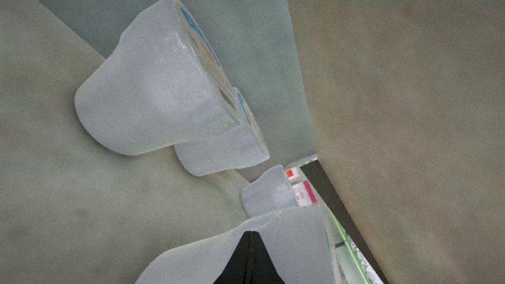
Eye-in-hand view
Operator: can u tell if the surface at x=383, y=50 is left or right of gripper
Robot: It's right for the surface at x=383, y=50.
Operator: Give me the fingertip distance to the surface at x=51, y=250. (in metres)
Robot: About 0.139 m from the surface at x=51, y=250.
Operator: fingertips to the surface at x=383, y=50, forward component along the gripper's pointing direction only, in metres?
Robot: Roughly 0.072 m ahead of the tips.
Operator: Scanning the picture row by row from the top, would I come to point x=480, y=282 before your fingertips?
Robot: No.
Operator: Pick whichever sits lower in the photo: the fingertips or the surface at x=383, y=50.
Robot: In the photo, the fingertips appear lower than the surface at x=383, y=50.
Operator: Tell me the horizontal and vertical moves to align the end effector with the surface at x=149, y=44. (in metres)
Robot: Roughly 0.077 m to the left and 0.103 m up.
